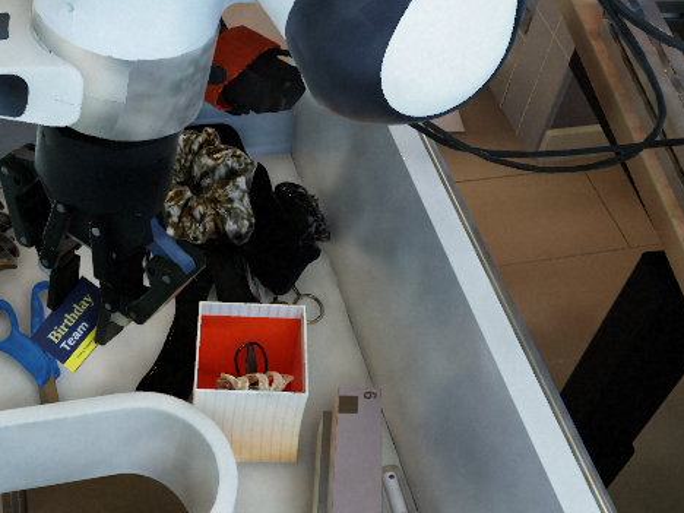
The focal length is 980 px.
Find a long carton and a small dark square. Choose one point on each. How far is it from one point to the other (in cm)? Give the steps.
Long carton: pixel (361, 418), depth ≈ 63.5 cm
Small dark square: pixel (72, 350), depth ≈ 60.8 cm
Gap in the image plane ≈ 18.9 cm
Depth gap = 63.5 - 60.8 = 2.7 cm
Straight-line distance = √(gap in the image plane² + depth gap²) = √(18.9² + 2.7²) = 19.1 cm
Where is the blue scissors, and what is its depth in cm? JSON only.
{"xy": [28, 350], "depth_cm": 71.5}
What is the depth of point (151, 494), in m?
1.32
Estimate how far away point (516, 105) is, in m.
1.85
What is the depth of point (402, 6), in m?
0.37
